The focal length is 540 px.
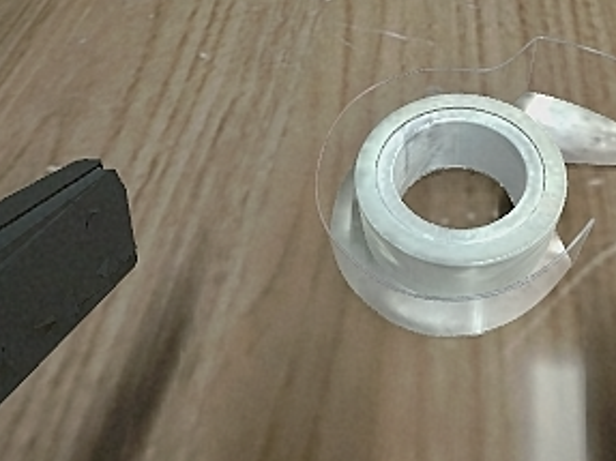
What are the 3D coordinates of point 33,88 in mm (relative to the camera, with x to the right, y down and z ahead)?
(-78, -44, 177)

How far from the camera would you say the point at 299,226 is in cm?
13.3

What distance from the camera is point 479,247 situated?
0.098 meters

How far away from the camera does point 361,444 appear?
10.6 cm

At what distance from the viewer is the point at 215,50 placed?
0.562 ft

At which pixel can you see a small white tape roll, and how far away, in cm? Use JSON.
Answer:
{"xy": [490, 129], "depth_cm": 11.3}

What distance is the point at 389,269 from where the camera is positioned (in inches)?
4.54

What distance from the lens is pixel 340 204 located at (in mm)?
132

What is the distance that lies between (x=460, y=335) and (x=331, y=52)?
0.313ft

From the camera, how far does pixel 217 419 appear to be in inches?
4.53

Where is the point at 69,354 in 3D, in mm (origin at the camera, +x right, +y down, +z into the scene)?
(-47, 25, 129)

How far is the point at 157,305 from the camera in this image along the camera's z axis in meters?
0.131

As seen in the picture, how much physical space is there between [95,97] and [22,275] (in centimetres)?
12.2
